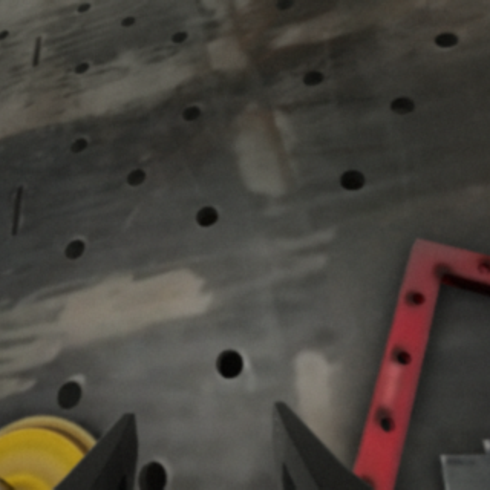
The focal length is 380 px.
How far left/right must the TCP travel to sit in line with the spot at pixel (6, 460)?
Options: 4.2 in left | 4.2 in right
4.2 in left
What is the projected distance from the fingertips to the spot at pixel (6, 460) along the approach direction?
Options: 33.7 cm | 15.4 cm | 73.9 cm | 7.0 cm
7.0 cm
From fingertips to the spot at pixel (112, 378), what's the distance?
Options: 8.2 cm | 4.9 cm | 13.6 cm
13.6 cm
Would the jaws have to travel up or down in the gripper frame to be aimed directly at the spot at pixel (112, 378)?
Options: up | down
down
